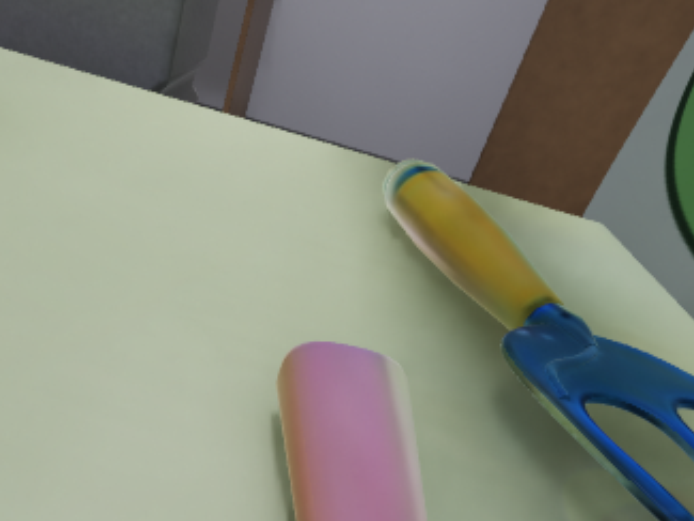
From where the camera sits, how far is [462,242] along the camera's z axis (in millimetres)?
273

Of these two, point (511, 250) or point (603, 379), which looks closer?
point (603, 379)

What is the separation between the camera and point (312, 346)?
0.523ft

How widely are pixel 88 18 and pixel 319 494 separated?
490mm

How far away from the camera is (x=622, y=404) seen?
0.199m

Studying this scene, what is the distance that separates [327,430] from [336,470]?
10 millimetres

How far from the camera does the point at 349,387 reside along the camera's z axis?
151 mm

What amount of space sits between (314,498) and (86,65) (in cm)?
49.0

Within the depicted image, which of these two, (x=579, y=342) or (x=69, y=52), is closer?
(x=579, y=342)

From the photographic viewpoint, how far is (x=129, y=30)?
0.489 metres

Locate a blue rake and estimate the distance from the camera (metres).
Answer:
(449, 223), 0.282 metres

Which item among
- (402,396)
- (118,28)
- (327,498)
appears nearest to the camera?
(327,498)

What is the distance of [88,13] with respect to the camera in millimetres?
483

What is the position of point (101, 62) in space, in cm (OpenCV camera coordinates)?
(-21.7, -17.5, 50.1)

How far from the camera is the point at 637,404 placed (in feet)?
0.654

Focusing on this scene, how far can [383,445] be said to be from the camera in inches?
5.54

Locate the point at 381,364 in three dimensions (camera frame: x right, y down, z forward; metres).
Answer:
(0.008, 0.027, 0.162)

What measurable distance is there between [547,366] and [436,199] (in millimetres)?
114
